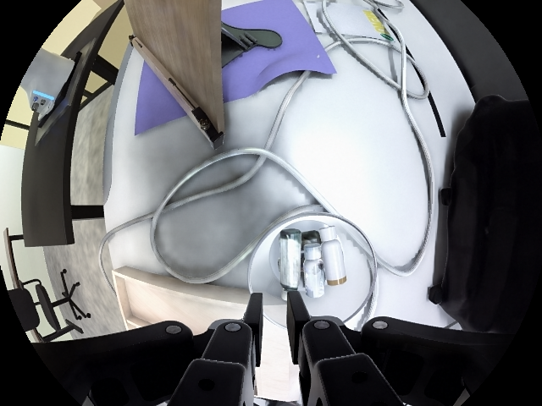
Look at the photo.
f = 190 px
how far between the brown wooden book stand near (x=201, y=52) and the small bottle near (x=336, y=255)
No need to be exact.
around 9 inches
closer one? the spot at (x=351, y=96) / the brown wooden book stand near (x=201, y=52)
the brown wooden book stand near (x=201, y=52)
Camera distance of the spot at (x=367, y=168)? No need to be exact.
around 9 inches
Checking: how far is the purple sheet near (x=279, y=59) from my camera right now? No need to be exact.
around 9 inches
